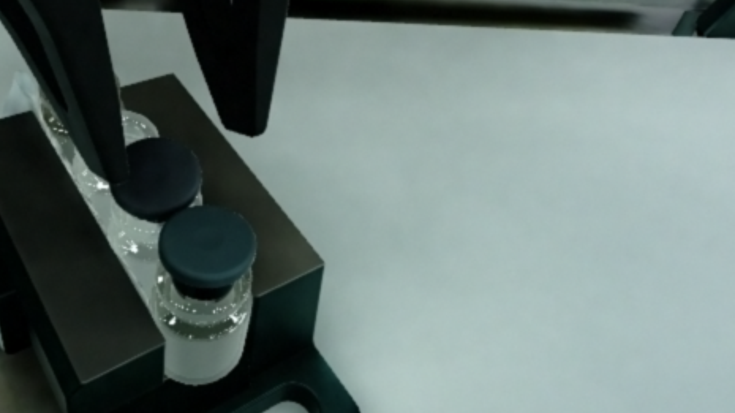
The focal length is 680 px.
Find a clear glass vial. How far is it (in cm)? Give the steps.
Pixel: (195, 350)
Opposite edges: (154, 321), (247, 328)
Apparent size = sqrt((247 - 154)^2 + (328 - 321)^2) = 93 px
Physical size: about 2.0 cm
Depth = focal length * physical size / apparent size = 680 * 2.0 / 93 = 14.6 cm
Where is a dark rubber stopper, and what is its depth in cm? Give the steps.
Pixel: (215, 249)
Opposite edges: (172, 282), (239, 215)
Apparent size = sqrt((239 - 172)^2 + (282 - 215)^2) = 95 px
Physical size: about 1.8 cm
Depth = focal length * physical size / apparent size = 680 * 1.8 / 95 = 12.9 cm
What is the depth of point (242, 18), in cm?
12.7
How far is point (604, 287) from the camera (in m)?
0.227
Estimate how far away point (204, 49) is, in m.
0.144
